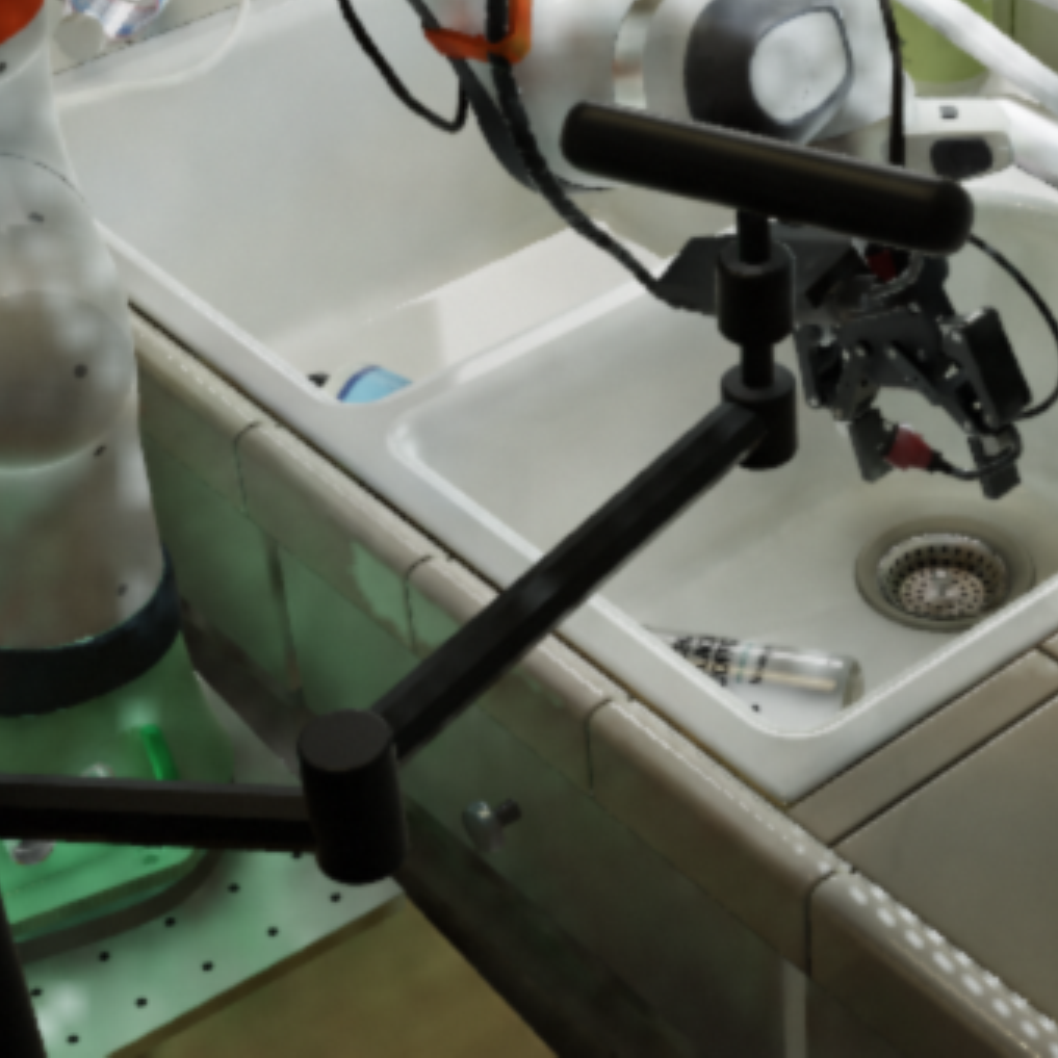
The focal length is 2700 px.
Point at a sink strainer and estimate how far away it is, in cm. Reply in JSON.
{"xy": [965, 591], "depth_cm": 168.5}
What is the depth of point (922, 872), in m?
1.200
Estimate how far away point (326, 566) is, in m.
1.426
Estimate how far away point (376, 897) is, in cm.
143.0
